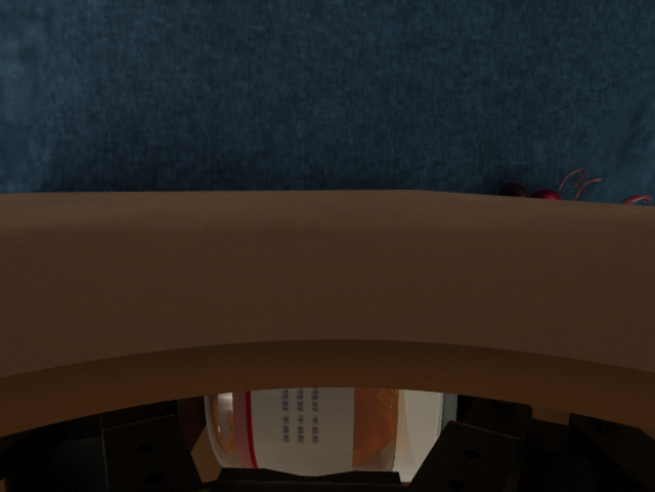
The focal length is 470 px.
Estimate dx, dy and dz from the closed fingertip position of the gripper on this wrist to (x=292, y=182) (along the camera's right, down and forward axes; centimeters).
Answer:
(-1.8, -7.5, 12.0)

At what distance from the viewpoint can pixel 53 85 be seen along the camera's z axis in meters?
0.246

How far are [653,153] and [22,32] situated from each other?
36.7 cm

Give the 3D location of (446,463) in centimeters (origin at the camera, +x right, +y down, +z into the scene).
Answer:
(1.9, 3.4, 7.3)

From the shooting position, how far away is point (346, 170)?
0.271 meters

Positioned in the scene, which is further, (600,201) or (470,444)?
(600,201)

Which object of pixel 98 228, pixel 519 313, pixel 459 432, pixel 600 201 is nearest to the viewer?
pixel 519 313

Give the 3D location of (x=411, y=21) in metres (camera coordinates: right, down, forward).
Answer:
(0.047, -0.126, 0.264)

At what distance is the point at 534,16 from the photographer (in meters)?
0.272

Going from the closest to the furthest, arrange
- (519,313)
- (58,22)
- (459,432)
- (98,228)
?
1. (519,313)
2. (98,228)
3. (459,432)
4. (58,22)

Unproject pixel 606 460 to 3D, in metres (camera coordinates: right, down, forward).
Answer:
(0.050, 0.039, 0.085)

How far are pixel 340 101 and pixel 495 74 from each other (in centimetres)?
9.3

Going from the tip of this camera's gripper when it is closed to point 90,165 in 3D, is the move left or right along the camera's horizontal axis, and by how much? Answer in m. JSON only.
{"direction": "left", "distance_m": 0.126}

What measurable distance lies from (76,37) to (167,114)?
0.058 m

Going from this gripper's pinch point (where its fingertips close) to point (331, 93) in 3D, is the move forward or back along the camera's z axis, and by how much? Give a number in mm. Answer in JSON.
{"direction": "forward", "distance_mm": 116}

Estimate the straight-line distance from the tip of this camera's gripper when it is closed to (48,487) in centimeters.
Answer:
7.7

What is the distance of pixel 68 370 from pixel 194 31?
268mm

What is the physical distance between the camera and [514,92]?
27.7 cm

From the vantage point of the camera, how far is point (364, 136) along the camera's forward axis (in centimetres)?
26.9

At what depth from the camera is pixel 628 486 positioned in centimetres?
7.9

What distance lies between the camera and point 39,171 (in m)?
0.251

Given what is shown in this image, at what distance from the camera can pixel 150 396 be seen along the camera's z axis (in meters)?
0.017

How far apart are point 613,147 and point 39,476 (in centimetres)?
32.2

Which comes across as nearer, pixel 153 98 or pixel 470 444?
pixel 470 444

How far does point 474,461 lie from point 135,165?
236 millimetres

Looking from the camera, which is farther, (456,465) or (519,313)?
(456,465)

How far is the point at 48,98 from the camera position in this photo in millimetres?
247
